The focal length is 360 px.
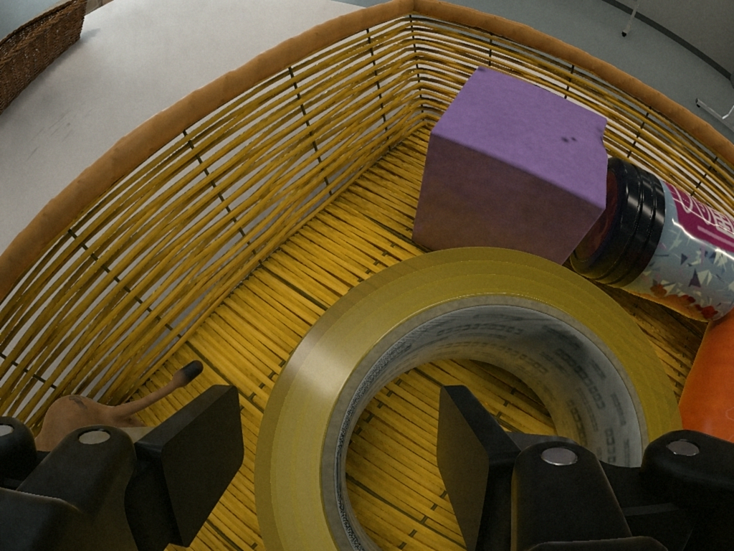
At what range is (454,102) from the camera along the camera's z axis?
0.366ft

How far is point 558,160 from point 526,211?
0.020 metres

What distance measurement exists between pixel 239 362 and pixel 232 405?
0.050m

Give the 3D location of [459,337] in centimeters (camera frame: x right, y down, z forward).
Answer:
(2.8, 1.9, 10.6)

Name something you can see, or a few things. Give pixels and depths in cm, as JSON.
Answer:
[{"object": "purple block", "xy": [490, 161], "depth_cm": 10.0}, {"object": "brown wicker basket", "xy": [51, 34], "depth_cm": 29.0}, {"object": "yellow tape", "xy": [535, 326], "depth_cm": 9.2}, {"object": "yellow basket", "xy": [315, 263], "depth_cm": 14.9}]

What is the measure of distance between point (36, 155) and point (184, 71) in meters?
0.150

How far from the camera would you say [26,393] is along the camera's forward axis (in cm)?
8.4

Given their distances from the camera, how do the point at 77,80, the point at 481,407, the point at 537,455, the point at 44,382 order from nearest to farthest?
1. the point at 537,455
2. the point at 481,407
3. the point at 44,382
4. the point at 77,80

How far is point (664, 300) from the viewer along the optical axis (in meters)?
0.117

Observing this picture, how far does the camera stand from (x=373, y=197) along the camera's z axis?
16.6 centimetres

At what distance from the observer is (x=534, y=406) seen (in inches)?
4.66

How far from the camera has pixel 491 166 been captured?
101 millimetres

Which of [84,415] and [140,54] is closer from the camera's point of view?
[84,415]

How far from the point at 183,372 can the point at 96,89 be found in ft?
1.090

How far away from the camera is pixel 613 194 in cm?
11.4

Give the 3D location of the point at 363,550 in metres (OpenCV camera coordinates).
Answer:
(-0.001, 0.064, 0.068)

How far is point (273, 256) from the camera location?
0.488 feet

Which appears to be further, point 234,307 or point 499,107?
point 234,307
